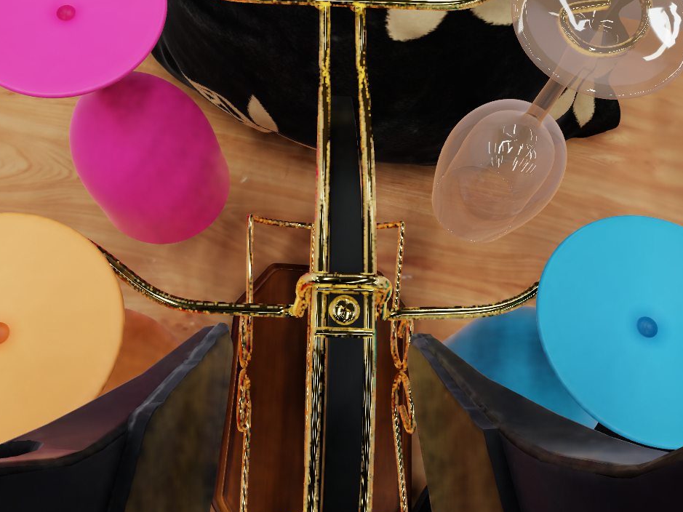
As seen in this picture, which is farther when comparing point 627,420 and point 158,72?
point 158,72

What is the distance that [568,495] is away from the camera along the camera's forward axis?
0.063 m

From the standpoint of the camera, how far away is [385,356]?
1.425 ft

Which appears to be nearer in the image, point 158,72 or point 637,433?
point 637,433

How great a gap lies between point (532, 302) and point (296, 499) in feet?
0.811

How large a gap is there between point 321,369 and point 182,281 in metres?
0.331

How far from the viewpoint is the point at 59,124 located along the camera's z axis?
510mm

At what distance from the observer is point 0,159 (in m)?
0.492

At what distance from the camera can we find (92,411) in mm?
89

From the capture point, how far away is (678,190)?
53.9 centimetres

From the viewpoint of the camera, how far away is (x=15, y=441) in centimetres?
7.7

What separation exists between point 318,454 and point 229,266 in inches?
13.13

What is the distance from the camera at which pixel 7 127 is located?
1.655ft

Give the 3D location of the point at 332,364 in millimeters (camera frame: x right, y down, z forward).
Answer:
(-2, 29, 156)

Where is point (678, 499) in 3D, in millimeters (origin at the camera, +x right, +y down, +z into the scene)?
(26, 19, 44)

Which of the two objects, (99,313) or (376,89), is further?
(376,89)

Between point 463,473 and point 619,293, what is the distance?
11.6 cm
